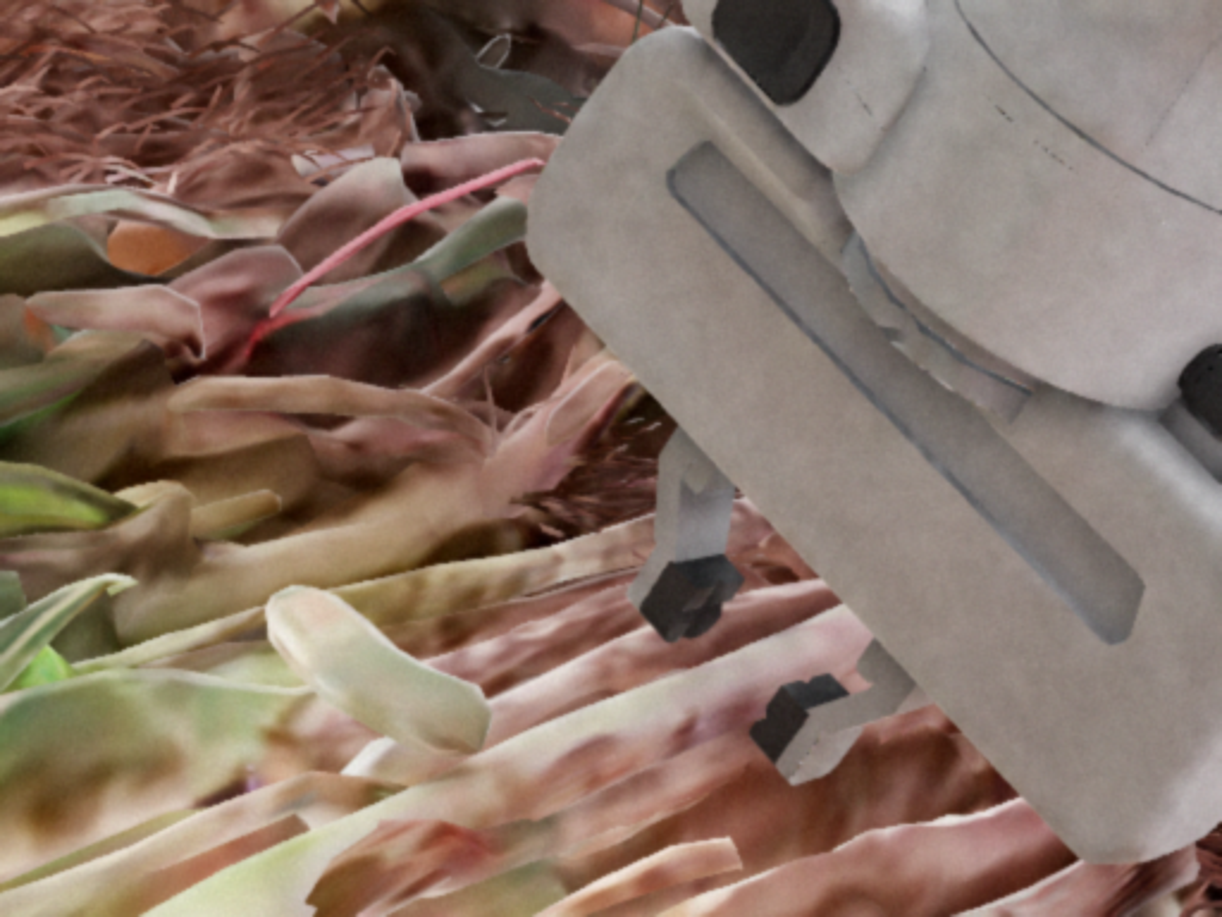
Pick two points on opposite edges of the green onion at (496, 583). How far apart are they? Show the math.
Physical size: about 1.1 cm
Edges: (490, 559), (501, 603)
Apparent size = sqrt((501 - 490)^2 + (603 - 559)^2) = 45 px
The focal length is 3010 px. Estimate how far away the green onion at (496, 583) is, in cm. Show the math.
Depth = focal length * physical size / apparent size = 3010 * 1.1 / 45 = 73.6 cm
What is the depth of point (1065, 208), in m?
0.554
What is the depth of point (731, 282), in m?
0.633
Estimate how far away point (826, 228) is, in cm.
61.2
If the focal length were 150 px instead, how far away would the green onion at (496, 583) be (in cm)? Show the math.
Depth = focal length * physical size / apparent size = 150 * 1.1 / 45 = 3.7 cm
